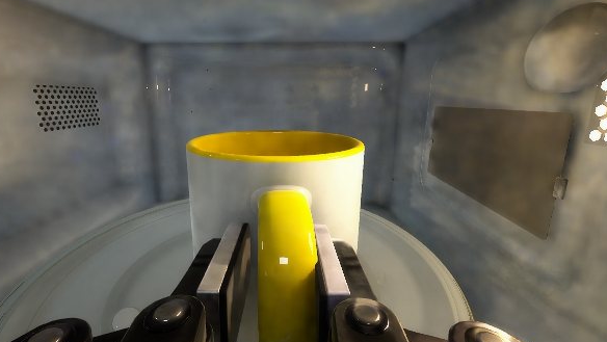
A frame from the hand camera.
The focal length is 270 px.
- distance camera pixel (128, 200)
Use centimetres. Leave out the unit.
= 26.9
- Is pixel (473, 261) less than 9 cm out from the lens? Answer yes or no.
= no
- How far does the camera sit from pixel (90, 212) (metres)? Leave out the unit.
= 0.226
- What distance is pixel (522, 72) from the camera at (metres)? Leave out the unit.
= 0.129
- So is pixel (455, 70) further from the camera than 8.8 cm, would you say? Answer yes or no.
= yes
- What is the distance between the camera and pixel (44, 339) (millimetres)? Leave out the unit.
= 41
